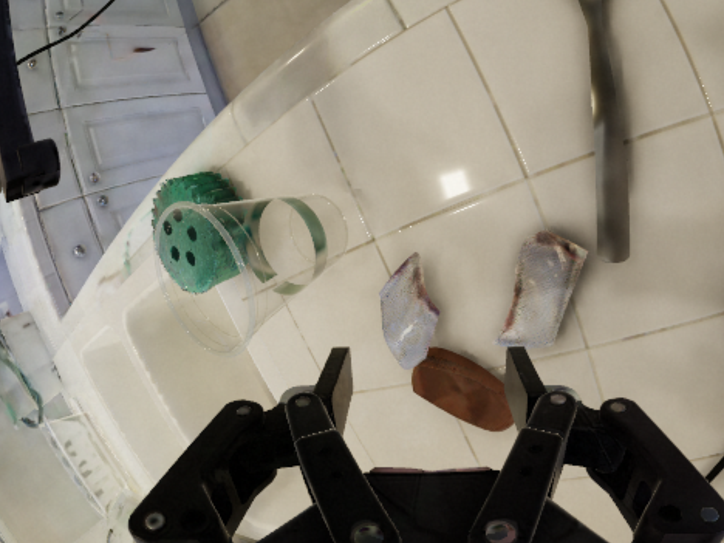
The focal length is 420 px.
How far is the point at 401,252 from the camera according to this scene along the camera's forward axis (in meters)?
0.275

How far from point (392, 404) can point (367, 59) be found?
0.258m

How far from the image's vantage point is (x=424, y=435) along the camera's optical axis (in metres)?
0.319

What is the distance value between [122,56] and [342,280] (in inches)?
56.44

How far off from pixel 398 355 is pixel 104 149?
4.072 ft

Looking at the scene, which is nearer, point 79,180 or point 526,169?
point 526,169

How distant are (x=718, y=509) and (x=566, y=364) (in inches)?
7.35

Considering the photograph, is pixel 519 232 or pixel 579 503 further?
pixel 579 503

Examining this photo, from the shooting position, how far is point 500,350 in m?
0.258

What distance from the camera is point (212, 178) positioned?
337mm

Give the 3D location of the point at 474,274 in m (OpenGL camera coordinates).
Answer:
(0.070, -0.002, -0.251)

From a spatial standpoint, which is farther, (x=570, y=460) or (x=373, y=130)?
(x=373, y=130)

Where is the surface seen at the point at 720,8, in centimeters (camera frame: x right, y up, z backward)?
(17.3, 14.1, -12.3)

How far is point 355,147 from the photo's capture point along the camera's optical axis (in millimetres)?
268

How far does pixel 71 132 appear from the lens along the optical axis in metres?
1.000

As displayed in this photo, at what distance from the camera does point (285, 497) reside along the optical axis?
643 millimetres

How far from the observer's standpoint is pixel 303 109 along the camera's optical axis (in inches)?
10.99

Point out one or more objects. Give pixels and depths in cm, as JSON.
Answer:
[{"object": "clear plastic cup", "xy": [256, 246], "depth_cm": 20.8}]
